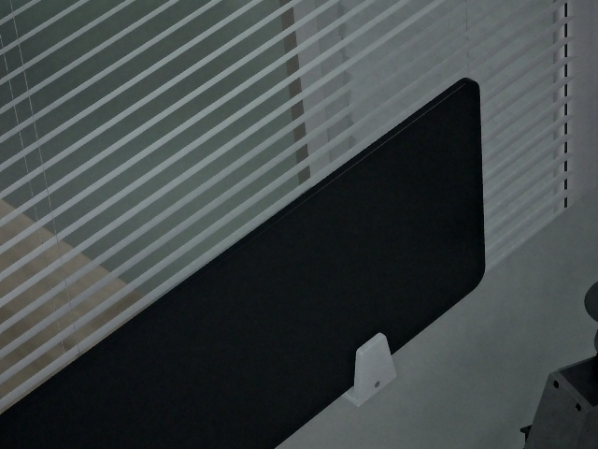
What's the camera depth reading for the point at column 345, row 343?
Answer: About 2.00 metres.
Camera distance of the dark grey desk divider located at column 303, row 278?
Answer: About 1.91 metres.
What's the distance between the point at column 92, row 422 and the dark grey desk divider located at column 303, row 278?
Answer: About 0.23 metres.
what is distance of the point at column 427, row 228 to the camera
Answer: About 2.01 metres.
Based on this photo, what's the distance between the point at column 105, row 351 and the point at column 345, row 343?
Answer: About 0.30 metres.
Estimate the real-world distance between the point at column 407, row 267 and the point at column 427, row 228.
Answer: About 0.04 metres.
